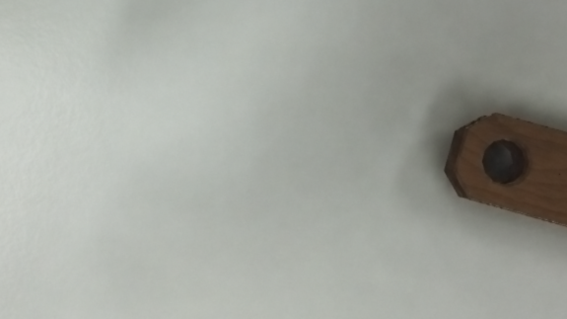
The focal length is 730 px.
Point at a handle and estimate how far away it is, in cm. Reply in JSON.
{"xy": [533, 187], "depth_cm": 22.7}
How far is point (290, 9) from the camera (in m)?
0.251
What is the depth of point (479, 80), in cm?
24.6
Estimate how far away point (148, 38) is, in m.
0.254
